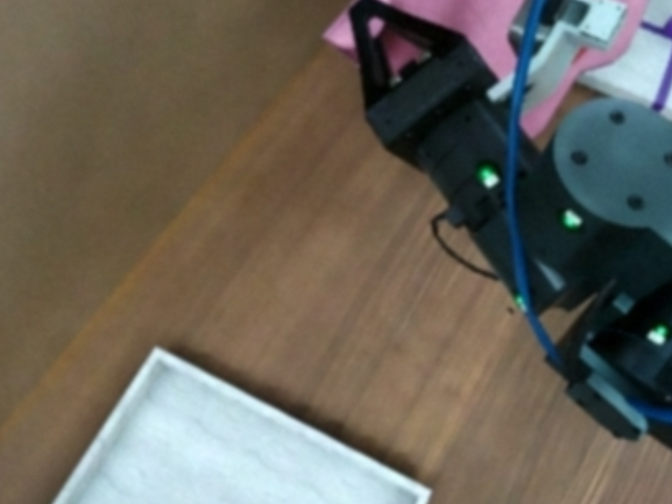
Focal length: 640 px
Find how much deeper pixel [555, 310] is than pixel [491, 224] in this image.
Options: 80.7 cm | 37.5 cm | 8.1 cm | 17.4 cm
37.5 cm
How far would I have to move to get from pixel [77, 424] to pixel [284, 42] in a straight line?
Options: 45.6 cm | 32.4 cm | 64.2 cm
45.6 cm
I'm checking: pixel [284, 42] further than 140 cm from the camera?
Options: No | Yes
No
